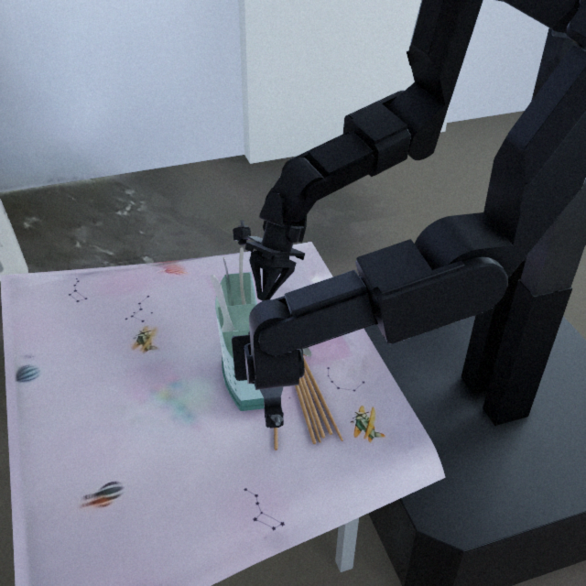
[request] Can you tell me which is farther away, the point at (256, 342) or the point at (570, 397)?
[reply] The point at (570, 397)
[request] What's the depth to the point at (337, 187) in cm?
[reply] About 125 centimeters
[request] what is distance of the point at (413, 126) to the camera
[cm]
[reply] About 127 centimeters
